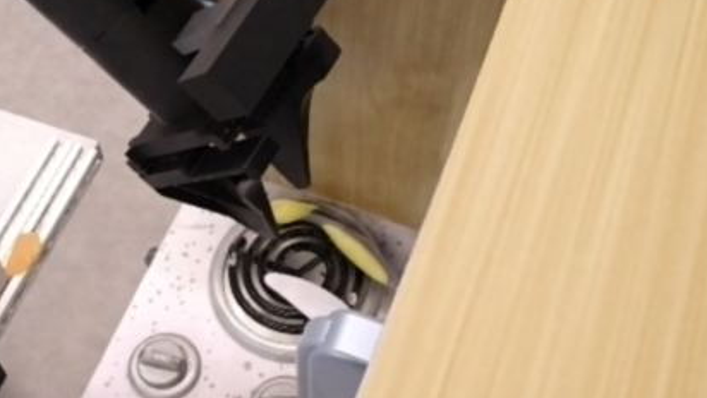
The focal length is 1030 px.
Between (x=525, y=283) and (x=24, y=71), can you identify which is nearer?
(x=525, y=283)

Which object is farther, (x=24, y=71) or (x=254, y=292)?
(x=24, y=71)

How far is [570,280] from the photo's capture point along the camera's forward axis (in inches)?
11.87

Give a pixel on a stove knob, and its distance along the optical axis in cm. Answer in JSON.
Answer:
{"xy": [157, 357], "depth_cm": 74.0}

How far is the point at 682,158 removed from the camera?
0.325 meters

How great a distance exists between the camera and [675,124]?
0.332 m

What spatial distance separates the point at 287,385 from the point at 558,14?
451 millimetres

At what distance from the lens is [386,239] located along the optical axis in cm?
82.3

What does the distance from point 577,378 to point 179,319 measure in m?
0.531

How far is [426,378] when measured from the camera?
0.284 meters

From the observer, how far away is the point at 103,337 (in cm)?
141.9

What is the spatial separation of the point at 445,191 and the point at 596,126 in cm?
5.5

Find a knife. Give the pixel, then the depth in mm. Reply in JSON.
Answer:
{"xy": [301, 289], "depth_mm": 768}

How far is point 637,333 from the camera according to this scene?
0.294 metres

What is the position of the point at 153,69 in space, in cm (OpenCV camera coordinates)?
(-9.3, -6.0, 47.4)

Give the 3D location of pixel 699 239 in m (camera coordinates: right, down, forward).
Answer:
(0.101, 0.012, 0.310)

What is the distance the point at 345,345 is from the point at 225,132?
0.169 meters

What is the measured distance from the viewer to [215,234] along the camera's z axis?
0.819 meters

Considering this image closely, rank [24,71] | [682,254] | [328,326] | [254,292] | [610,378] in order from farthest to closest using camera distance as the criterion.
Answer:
[24,71]
[254,292]
[328,326]
[682,254]
[610,378]
